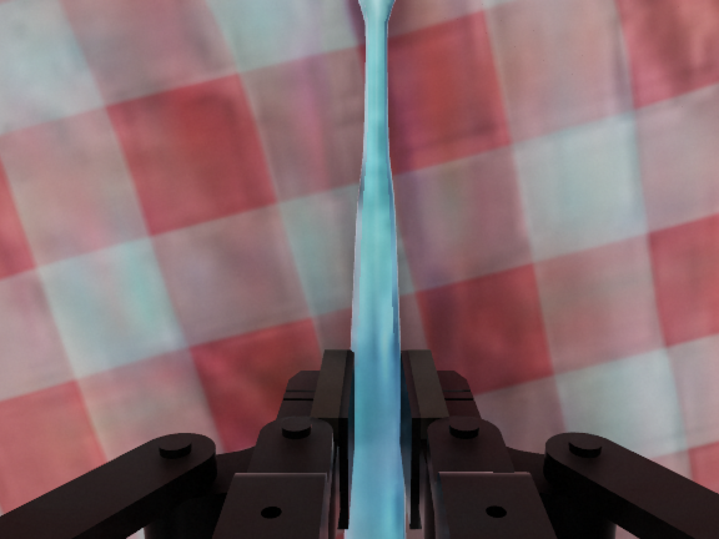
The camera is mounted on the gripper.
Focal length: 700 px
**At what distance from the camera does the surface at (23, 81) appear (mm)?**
I'd say 163 mm.

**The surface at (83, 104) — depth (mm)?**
It's about 164 mm away.

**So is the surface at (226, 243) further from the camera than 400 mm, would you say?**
no

